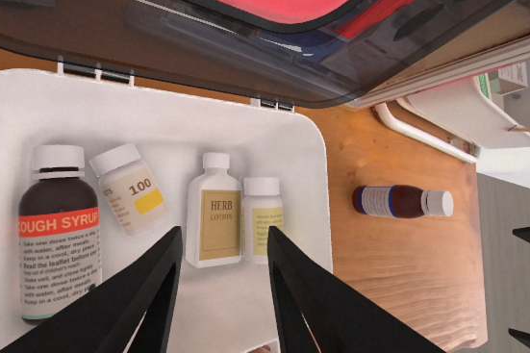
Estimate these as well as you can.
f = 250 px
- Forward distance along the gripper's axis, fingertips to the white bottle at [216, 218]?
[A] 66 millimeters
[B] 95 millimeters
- B
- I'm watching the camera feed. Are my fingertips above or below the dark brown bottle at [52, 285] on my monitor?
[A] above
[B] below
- A
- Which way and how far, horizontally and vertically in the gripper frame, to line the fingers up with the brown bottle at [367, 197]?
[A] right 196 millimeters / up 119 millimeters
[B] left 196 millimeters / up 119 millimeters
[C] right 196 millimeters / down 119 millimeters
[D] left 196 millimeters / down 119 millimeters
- C
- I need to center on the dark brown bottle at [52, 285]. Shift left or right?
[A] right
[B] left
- B
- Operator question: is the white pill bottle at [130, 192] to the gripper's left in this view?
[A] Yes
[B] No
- A
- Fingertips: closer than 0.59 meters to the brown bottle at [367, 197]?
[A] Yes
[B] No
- A
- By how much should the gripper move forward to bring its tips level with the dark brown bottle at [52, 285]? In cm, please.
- 2.1 centimeters
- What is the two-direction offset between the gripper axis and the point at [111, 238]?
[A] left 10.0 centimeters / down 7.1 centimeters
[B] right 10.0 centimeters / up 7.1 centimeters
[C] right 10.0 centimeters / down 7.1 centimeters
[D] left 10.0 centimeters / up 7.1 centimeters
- A
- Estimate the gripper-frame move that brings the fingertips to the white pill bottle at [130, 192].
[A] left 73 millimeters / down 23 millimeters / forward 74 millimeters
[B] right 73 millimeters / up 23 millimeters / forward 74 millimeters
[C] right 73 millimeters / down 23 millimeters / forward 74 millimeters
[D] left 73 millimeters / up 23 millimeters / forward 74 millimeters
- A
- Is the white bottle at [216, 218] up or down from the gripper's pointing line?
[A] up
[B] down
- B
